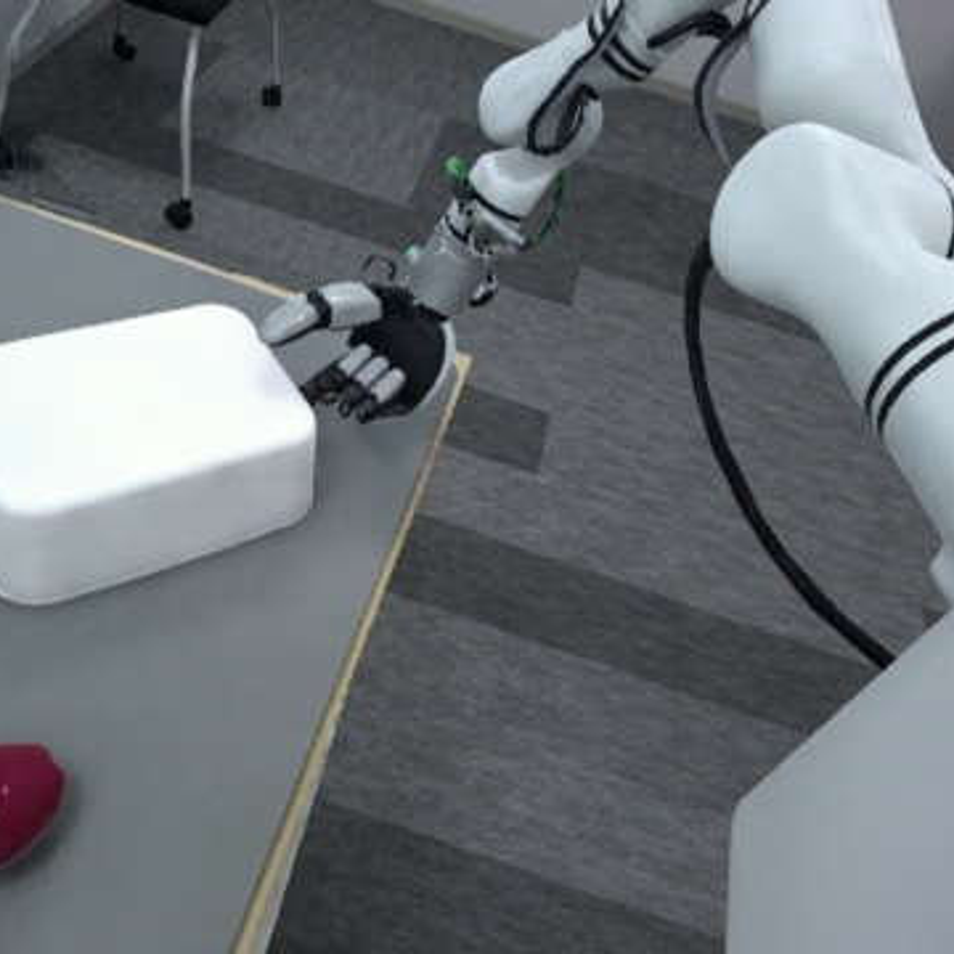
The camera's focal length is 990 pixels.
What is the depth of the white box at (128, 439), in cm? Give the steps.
Physical size ≈ 21.1 cm
Edges: (94, 326), (167, 566)
Apparent size = sqrt((167 - 94)^2 + (566 - 326)^2) = 251 px
Distance from the camera = focal length * physical size / apparent size = 990 * 21.1 / 251 = 83.2 cm
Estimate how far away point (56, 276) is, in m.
1.01
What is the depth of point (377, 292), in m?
0.85
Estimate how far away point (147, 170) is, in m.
2.56
